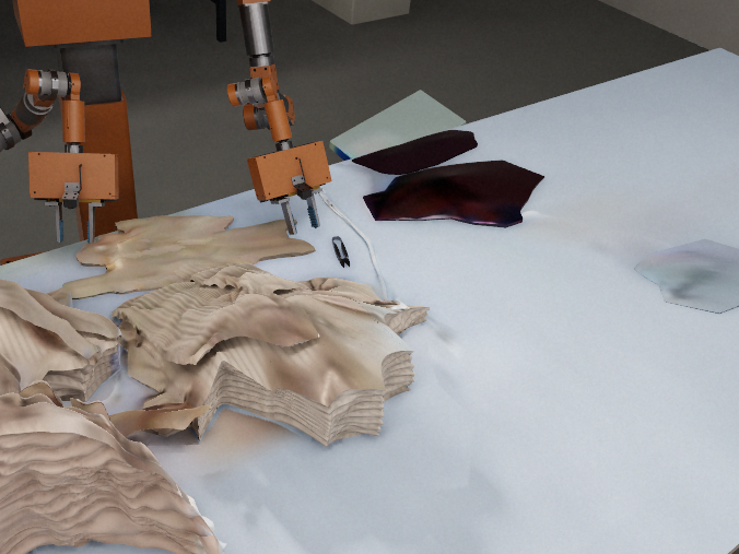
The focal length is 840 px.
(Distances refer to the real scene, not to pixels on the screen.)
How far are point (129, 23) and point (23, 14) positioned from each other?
0.218 meters

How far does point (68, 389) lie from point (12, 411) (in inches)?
12.60

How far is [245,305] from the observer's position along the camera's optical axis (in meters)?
1.381

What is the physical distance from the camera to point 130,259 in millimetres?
1669

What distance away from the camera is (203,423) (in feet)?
4.433

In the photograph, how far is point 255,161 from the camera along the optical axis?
166.3cm

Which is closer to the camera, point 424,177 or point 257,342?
point 257,342

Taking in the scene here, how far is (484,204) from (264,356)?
0.779m

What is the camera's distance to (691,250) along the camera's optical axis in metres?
1.877

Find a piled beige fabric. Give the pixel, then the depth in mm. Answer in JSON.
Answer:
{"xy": [340, 392], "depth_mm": 1295}

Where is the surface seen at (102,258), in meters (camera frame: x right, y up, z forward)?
(-0.529, 0.037, 1.662)

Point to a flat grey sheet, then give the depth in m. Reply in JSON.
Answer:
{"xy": [715, 287], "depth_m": 1.769}

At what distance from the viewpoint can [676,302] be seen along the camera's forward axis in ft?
5.694

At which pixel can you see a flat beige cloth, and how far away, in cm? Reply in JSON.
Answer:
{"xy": [161, 240], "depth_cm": 171.9}

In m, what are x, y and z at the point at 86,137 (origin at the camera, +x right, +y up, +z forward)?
(-0.671, 0.332, 1.992)

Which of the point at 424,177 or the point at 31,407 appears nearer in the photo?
the point at 31,407

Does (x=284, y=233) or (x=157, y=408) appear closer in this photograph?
(x=157, y=408)

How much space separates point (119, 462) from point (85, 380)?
32.3 cm

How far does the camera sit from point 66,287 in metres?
1.586

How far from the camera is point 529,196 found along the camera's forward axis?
78.84 inches
